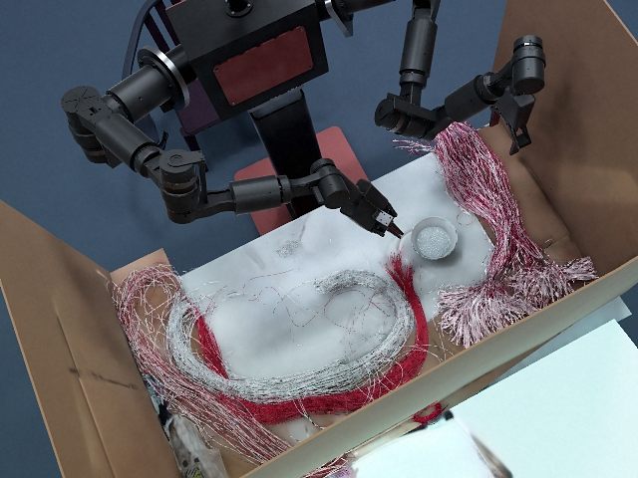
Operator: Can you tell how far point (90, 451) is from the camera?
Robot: 1.14 metres
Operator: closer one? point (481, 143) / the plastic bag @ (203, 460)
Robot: The plastic bag @ (203, 460)
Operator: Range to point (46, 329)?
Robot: 1.23 metres
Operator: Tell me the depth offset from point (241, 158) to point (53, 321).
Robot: -1.29 metres
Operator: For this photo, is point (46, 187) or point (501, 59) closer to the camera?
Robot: Point (501, 59)
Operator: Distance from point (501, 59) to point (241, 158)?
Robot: 1.24 metres
